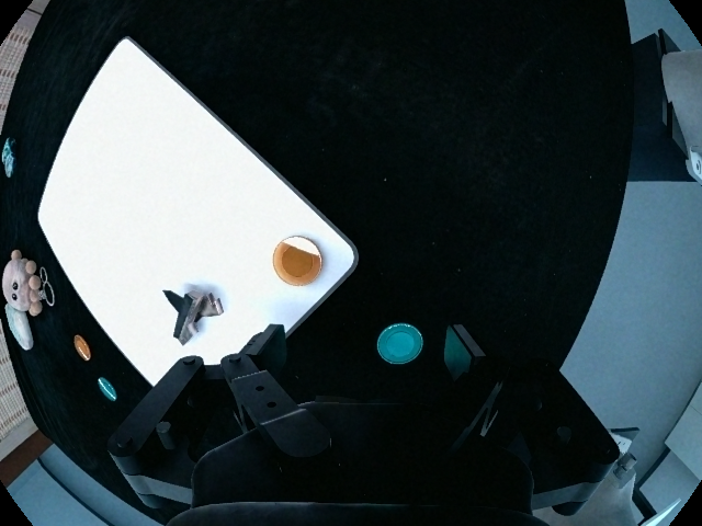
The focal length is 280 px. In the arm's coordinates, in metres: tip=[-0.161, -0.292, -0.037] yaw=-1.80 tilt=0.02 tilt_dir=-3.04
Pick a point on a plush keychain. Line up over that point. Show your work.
Plush keychain: at (31, 286)
Spot straight below the gripper: (365, 313)
Gap right in the picture ≈ -0.398 m
Gap up in the picture ≈ 0.009 m
Picture right, in the arm's axes = (cos(yaw), sin(yaw)) = (cos(-1.80), sin(-1.80)) = (-0.227, -0.974)
Picture up, in the arm's axes = (-sin(yaw), cos(yaw)) = (0.974, -0.227)
Move = gap right × picture right + gap up × picture up = -0.398 × (-0.227, -0.974) + 0.009 × (0.974, -0.227) = (0.099, 0.386) m
New position = tip + move = (-0.161, -0.292) + (0.099, 0.386) = (-0.062, 0.094) m
Length of the move = √(0.099² + 0.386²) = 0.398 m
Lined up to begin with (within 0.02 m)? 0.398 ≥ 0.02, so no
